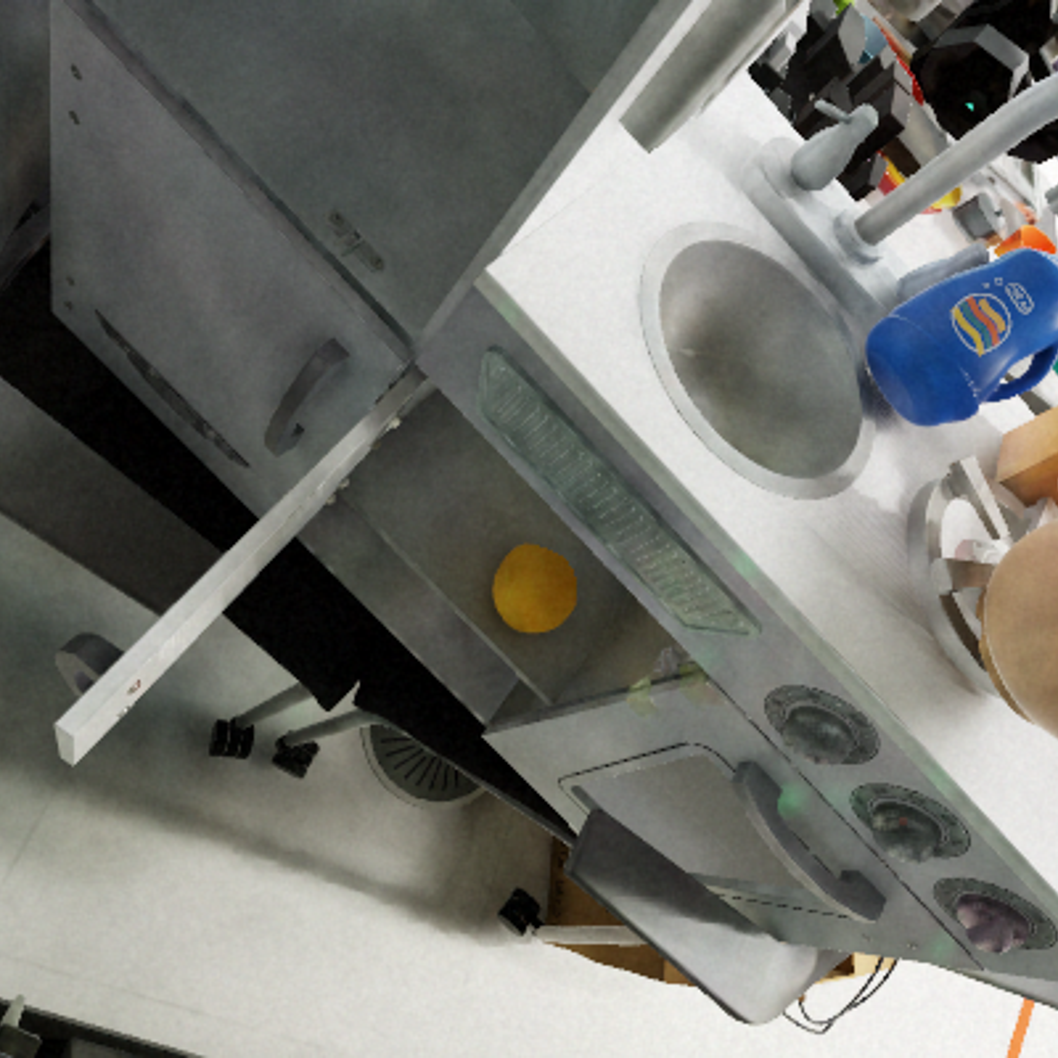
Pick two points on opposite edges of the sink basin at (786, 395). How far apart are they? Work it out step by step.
True span ≈ 16.3 cm
Edges: (670, 230), (843, 489)
Span in the image = √((843 − 670)² + (489 − 230)²) = 311 px
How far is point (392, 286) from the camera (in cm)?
42.0
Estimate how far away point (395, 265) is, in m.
0.43
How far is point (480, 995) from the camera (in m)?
1.10
